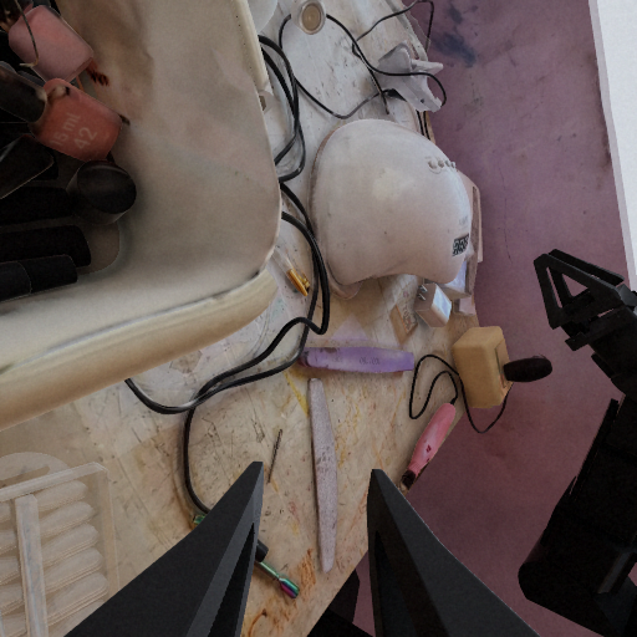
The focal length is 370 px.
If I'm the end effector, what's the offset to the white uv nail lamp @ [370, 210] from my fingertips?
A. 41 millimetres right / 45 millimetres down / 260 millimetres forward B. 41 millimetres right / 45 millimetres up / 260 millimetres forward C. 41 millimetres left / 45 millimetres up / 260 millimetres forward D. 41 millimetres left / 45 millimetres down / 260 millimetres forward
B.
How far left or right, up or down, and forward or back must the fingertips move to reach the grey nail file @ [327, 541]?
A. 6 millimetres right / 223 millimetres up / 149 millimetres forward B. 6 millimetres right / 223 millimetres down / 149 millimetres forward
B.
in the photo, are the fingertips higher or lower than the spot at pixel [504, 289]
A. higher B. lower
B.
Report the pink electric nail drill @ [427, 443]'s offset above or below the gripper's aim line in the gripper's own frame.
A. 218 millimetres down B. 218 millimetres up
A.
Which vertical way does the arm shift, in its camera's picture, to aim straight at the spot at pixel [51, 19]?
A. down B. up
B.
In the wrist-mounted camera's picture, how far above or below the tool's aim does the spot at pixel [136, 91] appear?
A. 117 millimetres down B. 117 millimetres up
B.
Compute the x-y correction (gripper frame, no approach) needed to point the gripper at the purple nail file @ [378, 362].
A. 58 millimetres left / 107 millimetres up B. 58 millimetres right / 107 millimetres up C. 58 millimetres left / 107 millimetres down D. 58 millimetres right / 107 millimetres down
D.
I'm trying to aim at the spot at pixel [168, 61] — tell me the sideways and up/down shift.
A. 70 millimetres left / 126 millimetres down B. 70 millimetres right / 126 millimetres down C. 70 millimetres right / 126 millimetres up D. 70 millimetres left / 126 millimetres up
D.
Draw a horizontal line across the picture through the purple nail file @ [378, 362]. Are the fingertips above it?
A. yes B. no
B.
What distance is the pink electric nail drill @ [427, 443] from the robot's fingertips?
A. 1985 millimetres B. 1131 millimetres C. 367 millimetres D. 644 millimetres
C.
